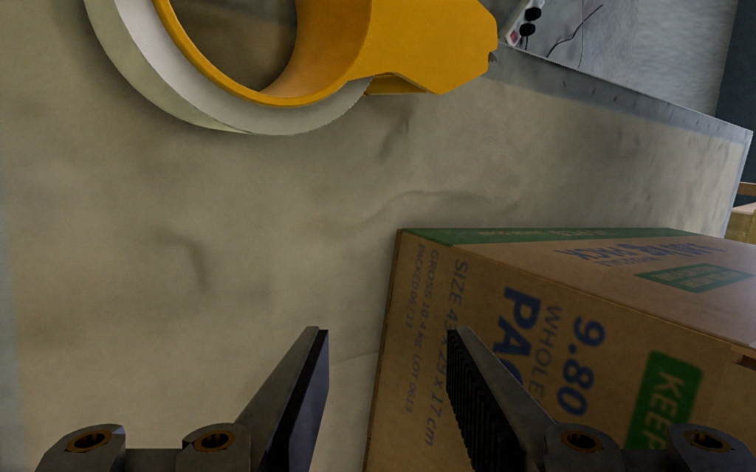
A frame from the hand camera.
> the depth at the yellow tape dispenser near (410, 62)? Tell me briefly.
About 0.171m from the camera.
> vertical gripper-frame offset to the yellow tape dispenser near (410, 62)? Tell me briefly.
0.104m up in the tool frame.
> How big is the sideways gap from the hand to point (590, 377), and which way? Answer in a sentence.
That's 0.081m right.
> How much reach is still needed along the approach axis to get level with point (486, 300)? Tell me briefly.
0.072m forward.
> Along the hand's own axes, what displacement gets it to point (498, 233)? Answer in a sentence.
Move 0.079m right, 0.025m up and 0.158m forward.
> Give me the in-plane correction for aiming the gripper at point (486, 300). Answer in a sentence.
I'd say 0.050m right and 0.001m up.
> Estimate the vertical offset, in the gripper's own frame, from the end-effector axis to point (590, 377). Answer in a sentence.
That's 0.020m down, gripper frame.
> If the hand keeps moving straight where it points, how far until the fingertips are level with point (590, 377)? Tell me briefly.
Roughly 0.030m ahead of the tips.
